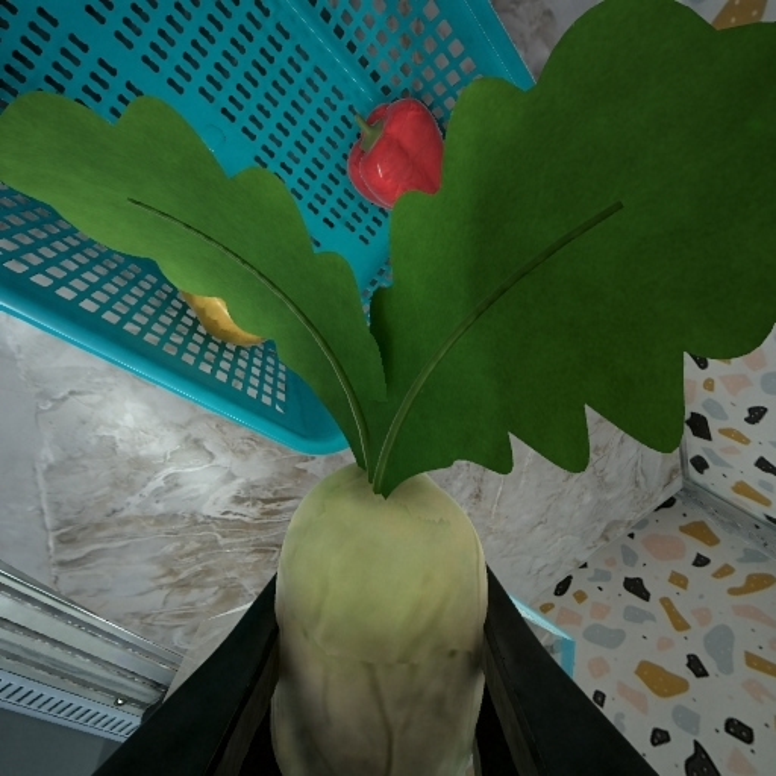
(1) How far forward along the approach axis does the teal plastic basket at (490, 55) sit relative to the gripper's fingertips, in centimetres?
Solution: 19 cm ahead.
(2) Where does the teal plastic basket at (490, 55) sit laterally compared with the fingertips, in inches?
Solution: Looks like 2 in right.
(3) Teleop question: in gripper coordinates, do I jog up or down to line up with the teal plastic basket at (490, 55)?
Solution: Go up.
